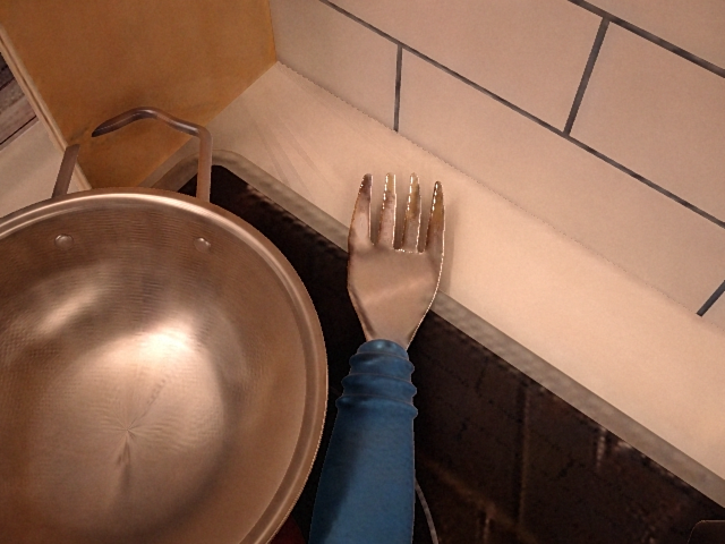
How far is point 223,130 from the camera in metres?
0.23

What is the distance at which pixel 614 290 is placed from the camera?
20.6cm

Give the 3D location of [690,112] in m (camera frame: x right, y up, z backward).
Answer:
(0.066, 0.032, -0.157)

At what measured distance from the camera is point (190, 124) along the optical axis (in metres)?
0.20

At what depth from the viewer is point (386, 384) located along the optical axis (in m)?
0.17

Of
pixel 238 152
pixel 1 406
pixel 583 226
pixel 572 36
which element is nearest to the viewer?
pixel 572 36

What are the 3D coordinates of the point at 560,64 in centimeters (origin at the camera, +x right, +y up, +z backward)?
(4.3, 4.6, -17.0)

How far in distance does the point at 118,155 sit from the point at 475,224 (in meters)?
0.10

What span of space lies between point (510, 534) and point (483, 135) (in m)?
0.10

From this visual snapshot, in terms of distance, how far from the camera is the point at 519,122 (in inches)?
7.60

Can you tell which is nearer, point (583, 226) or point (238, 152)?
point (583, 226)

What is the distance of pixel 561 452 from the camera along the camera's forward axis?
18.1 cm

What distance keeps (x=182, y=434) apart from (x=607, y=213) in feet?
0.39

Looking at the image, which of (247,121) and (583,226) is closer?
(583,226)

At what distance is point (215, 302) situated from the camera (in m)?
0.19

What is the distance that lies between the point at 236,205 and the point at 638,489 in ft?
0.41

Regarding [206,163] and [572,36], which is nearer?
[572,36]

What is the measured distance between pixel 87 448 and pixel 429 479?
8.0cm

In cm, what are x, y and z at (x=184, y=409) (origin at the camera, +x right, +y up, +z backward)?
(-4.3, -3.3, -18.6)

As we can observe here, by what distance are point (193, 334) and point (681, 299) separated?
12.6 centimetres

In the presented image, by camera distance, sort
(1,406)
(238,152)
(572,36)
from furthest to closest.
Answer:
(238,152), (1,406), (572,36)

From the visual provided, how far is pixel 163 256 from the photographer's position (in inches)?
7.57

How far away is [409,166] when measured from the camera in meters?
0.23
